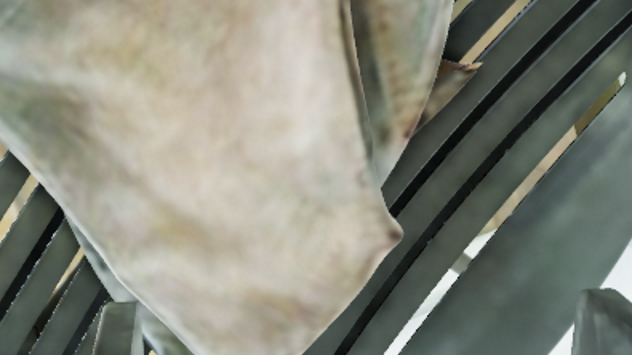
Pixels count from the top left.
(1) Which is further into the scene, the spot at (x=335, y=275) or the spot at (x=397, y=331)? Reply in plain English.
Solution: Of the pair the spot at (x=335, y=275) and the spot at (x=397, y=331), the one farther out is the spot at (x=397, y=331).
(2) Which is nearer in depth, the spot at (x=268, y=221) or the spot at (x=584, y=122)? Reply in plain English.
Solution: Of the spot at (x=268, y=221) and the spot at (x=584, y=122), the one in front from the camera's view is the spot at (x=268, y=221).
(3) Give me the range from the camera to the spot at (x=82, y=39). Reply in plain English.
Solution: The camera sees the spot at (x=82, y=39) at a depth of 411 millimetres.
(4) the spot at (x=335, y=61) further than 500 millimetres from cam
Solution: No
